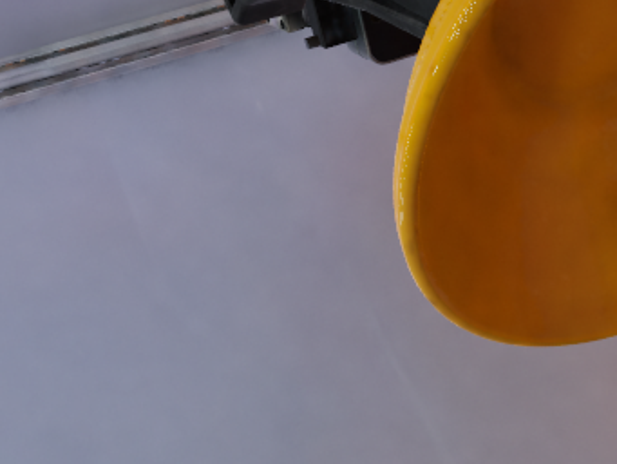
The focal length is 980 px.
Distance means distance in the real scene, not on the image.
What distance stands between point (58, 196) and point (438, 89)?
719 mm

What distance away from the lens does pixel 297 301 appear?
0.74 m

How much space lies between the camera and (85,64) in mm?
889

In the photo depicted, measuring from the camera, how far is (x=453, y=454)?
2.112 feet

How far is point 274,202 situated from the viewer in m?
0.80

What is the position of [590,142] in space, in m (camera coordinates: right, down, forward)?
(0.063, -0.020, 0.214)

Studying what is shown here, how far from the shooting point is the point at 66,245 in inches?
31.17

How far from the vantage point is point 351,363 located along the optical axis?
2.289 ft

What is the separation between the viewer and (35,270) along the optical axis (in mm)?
778

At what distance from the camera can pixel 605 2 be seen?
0.20 m

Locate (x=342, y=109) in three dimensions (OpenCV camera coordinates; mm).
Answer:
(31, -106, 866)

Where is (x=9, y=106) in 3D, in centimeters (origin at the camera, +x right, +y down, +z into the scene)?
(-25.4, -10.7, 89.2)

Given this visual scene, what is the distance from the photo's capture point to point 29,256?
31.01 inches
